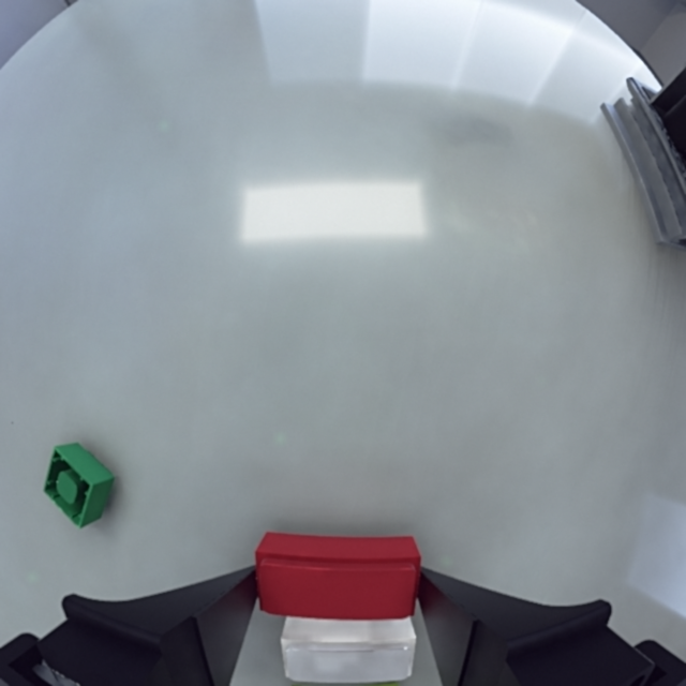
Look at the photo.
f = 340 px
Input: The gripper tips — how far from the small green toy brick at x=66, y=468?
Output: about 15.4 cm
